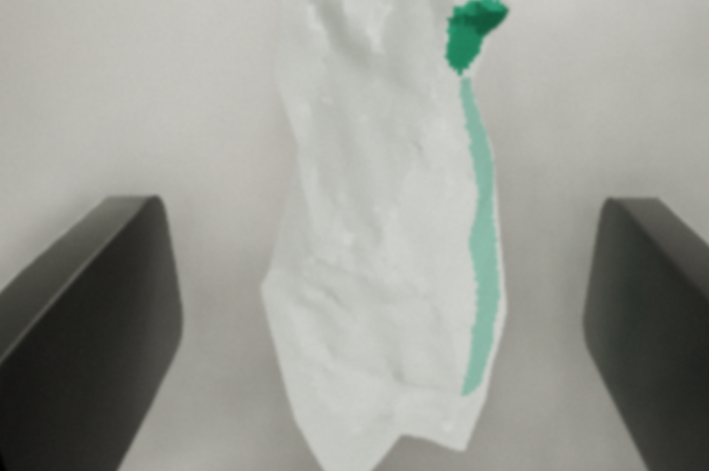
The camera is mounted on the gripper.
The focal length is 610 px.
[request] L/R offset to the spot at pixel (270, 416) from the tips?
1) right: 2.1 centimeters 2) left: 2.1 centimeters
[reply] 2
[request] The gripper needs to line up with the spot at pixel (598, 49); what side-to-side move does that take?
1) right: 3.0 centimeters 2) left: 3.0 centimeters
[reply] 1
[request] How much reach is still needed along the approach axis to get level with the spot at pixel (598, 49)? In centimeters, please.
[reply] 1.2 centimeters
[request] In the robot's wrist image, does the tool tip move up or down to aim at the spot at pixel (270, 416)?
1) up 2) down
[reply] 2
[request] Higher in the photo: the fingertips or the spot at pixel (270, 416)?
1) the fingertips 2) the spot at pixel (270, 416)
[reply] 1
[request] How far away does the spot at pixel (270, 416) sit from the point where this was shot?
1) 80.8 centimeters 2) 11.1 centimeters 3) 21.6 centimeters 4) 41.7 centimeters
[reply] 2
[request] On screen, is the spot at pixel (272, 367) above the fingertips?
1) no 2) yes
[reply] 1
